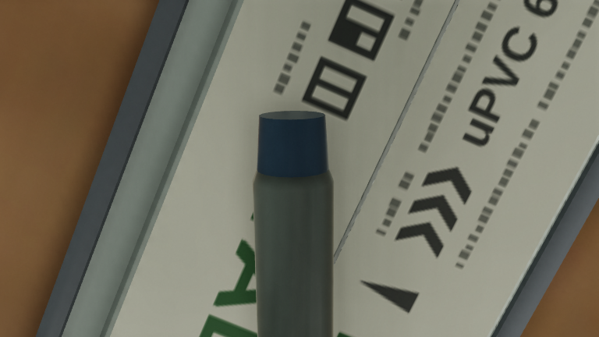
I'm wondering how far the grey pen located at 300,260 is from the point at 298,30.
1) 48 mm
2) 23 mm
1)
Tell me the distance from the camera to the point at 342,129.
1) 243 mm
2) 123 mm
2)
Need the closer of the grey pen located at 300,260 and the point at 532,250 to the camera.
1) the grey pen located at 300,260
2) the point at 532,250
1)
When you look at this picture and think about how far things are from the camera, which would you say is nearer, the point at 570,223 or the point at 397,161?
1) the point at 570,223
2) the point at 397,161
2)
what's the real distance the point at 397,161 to the point at 342,129
1) 27 mm
2) 56 mm
3) 13 mm
3)
From this vantage point, how far off is the point at 598,112?
1) 69 mm
2) 121 mm
2)
Based on this photo, what's the distance between the point at 598,112 and the point at 444,212?
1) 37 mm
2) 75 mm
1)
Estimate the camera's range to the point at 298,30.
1) 119 mm
2) 73 mm
1)
